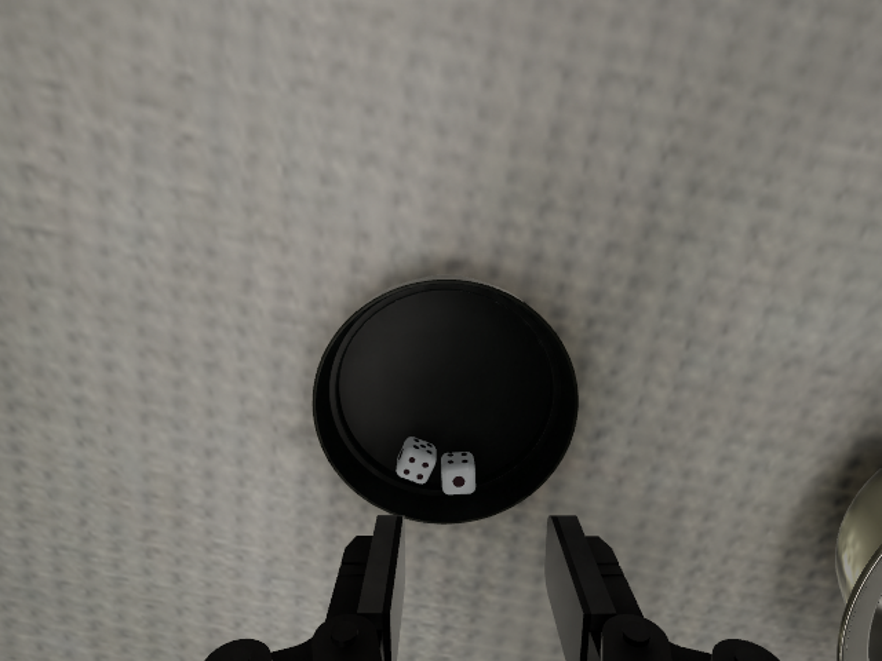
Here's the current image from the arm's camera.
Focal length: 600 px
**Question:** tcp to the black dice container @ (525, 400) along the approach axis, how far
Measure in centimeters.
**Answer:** about 5.8 cm

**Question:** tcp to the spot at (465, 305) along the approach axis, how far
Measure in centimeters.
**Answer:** about 5.7 cm

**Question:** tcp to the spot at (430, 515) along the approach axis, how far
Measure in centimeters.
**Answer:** about 4.5 cm

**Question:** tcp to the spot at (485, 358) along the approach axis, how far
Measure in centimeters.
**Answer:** about 5.8 cm

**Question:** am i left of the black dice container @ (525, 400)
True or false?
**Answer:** true

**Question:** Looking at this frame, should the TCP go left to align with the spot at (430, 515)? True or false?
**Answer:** true

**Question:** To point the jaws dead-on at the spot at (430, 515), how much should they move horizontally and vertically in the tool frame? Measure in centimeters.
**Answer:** left: 1.3 cm and down: 1.7 cm

